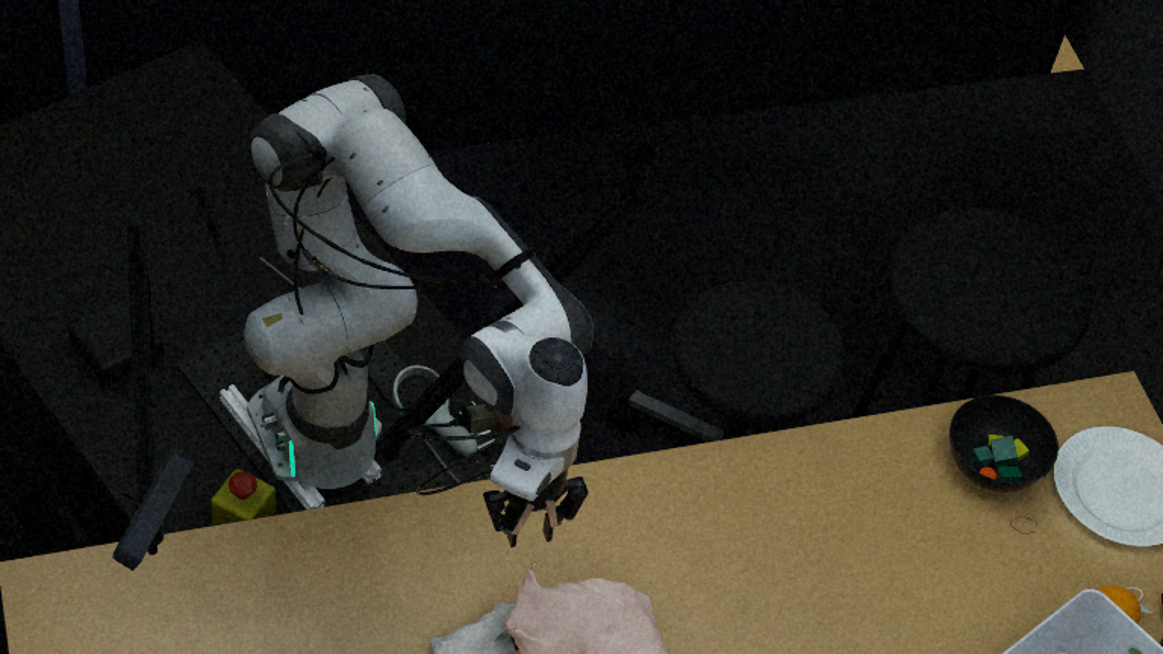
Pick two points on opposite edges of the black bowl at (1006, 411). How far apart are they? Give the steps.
Real size ~ 17.6 cm
Edge pixels: (949, 444), (1058, 444)
Size in pixels = 1058 - 949 = 109 px
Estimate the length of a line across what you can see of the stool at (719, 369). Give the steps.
Real size ~ 28.5 cm
Edge pixels: (673, 333), (788, 422)
Size in pixels = sqrt((788 - 673)**2 + (422 - 333)**2) = 145 px
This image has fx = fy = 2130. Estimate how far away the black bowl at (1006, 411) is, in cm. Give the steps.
Distance = focal length * real size / size in pixels = 2130 * 17.6 / 109 = 343.9 cm
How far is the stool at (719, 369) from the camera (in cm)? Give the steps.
Distance = focal length * real size / size in pixels = 2130 * 28.5 / 145 = 418.7 cm
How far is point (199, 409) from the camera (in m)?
3.38
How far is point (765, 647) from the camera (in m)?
3.11
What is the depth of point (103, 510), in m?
4.08
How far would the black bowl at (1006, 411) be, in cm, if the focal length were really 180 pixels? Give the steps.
Distance = focal length * real size / size in pixels = 180 * 17.6 / 109 = 29.1 cm
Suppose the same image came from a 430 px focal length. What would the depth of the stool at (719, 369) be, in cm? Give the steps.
Distance = focal length * real size / size in pixels = 430 * 28.5 / 145 = 84.5 cm
